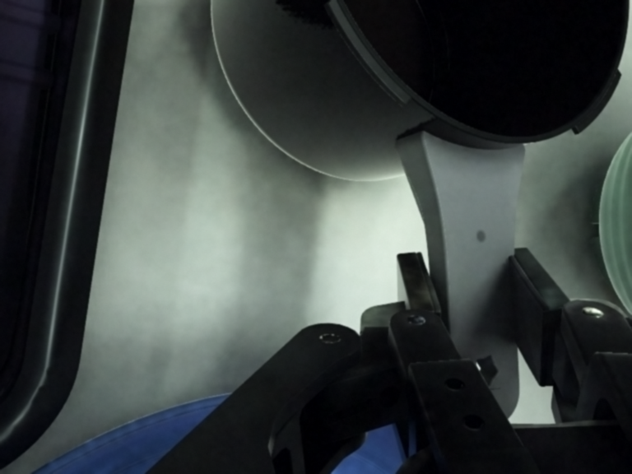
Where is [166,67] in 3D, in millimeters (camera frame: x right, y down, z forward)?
(-53, -60, 207)

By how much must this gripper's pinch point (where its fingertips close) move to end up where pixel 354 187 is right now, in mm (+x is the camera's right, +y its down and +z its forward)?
(-27, -31, 68)

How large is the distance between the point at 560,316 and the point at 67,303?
0.126m

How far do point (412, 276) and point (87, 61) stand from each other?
0.108m

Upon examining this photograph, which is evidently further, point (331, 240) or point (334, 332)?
point (331, 240)

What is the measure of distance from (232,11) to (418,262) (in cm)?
9.2

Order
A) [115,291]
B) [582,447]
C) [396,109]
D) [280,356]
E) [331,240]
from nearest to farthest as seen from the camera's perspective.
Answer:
[582,447] < [280,356] < [396,109] < [115,291] < [331,240]

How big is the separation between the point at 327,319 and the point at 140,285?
73 millimetres

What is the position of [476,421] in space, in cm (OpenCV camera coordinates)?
(2.4, 2.8, 8.7)

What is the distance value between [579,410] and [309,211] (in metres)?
0.136

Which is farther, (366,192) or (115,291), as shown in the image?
(366,192)

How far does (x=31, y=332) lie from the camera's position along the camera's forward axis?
15.5 cm

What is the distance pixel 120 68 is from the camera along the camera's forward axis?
0.172 metres

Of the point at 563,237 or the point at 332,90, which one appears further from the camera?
the point at 563,237

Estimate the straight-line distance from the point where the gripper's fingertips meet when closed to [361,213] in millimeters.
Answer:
76

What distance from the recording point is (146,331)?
0.653 ft

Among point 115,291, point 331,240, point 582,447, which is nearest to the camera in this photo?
point 582,447

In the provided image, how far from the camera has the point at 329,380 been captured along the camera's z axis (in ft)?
0.376

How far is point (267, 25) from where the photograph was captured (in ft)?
0.516

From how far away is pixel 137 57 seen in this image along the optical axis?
20.2 cm

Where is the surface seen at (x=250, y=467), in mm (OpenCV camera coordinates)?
(-10, 35, 90)

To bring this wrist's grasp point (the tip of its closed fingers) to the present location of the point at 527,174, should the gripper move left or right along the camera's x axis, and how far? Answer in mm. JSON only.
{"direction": "right", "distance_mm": 59}

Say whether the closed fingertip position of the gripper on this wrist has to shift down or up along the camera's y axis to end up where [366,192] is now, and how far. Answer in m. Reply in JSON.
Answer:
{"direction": "up", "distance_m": 0.030}

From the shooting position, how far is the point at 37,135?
185mm

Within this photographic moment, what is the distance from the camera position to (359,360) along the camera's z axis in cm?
12.0

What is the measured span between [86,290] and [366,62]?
9.9 cm

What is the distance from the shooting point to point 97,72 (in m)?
0.166
